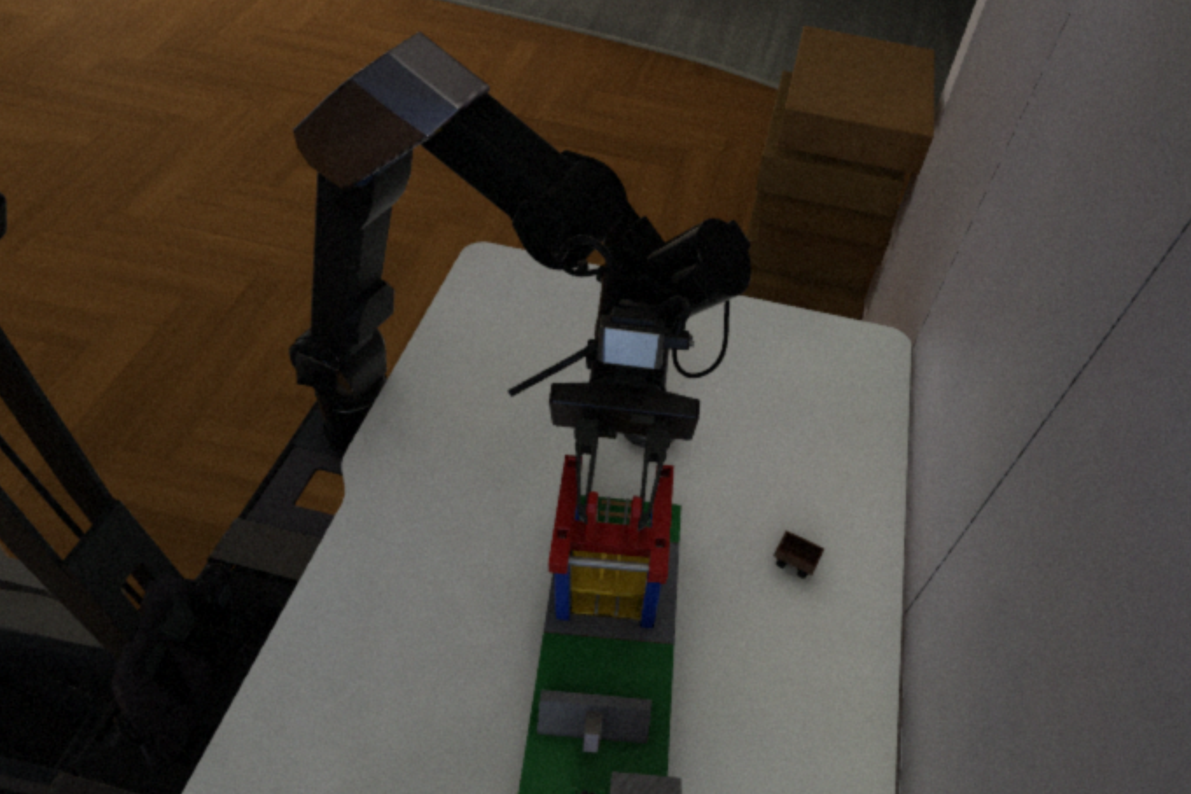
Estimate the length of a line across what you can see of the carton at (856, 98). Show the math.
Actual size ≈ 29.8 cm
Endpoints: (790, 85), (933, 113)
Size in pixels = √((933 − 790)² + (113 − 85)²) = 146 px
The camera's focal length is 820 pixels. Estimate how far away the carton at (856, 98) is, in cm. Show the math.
Distance from the camera = focal length × actual size ÷ size in pixels = 820 × 29.8 ÷ 146 = 167.4 cm
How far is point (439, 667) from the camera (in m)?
0.74
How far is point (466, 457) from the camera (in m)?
0.88
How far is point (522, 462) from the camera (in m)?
0.88
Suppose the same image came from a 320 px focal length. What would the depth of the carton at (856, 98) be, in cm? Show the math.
Distance from the camera = focal length × actual size ÷ size in pixels = 320 × 29.8 ÷ 146 = 65.3 cm
